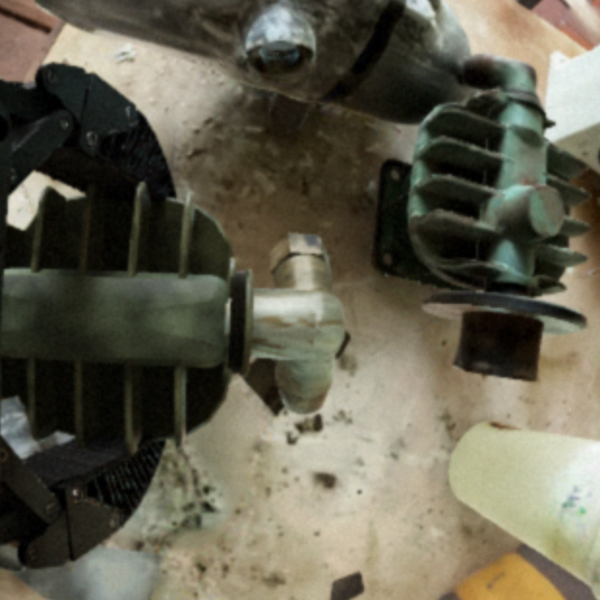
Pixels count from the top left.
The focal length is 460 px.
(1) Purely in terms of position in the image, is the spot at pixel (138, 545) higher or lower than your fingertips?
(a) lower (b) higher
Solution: (a)
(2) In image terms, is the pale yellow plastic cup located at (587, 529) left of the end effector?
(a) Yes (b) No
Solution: (b)
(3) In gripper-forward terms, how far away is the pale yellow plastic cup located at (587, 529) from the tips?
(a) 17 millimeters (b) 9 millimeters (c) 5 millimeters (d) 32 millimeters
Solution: (d)
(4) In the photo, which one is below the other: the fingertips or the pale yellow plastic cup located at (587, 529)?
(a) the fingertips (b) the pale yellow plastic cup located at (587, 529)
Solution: (b)
